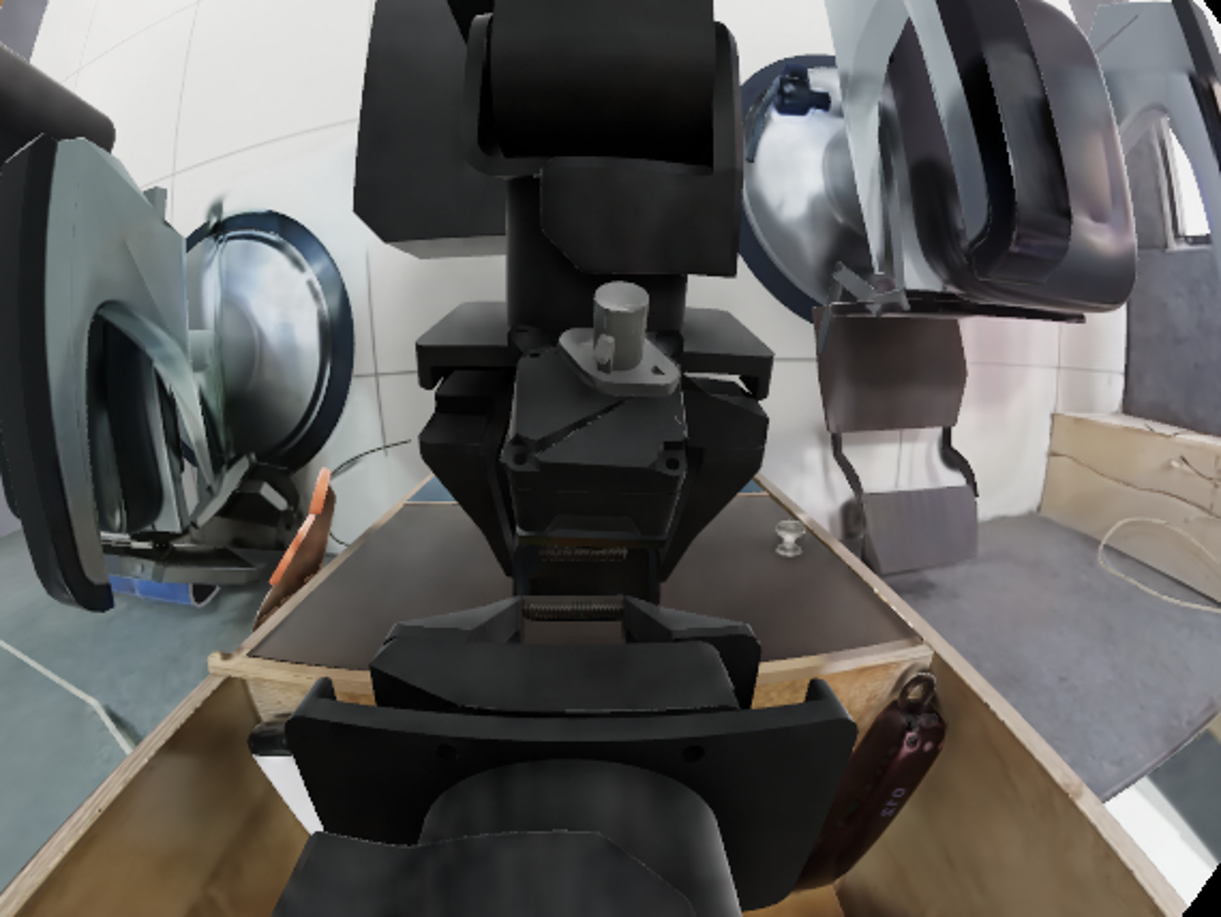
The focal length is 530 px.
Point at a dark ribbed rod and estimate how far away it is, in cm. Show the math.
Location: (594, 609)
Opposite edges: (523, 606), (622, 606)
Apparent span = 622 − 523 = 99 px
Real span ≈ 3.4 cm
Depth = focal length × real span / apparent span = 530 × 3.4 / 99 = 18.2 cm
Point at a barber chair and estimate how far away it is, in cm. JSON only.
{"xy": [71, 301], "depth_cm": 34.7}
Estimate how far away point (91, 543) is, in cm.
37.6
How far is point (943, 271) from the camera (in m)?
0.506
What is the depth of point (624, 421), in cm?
7.4
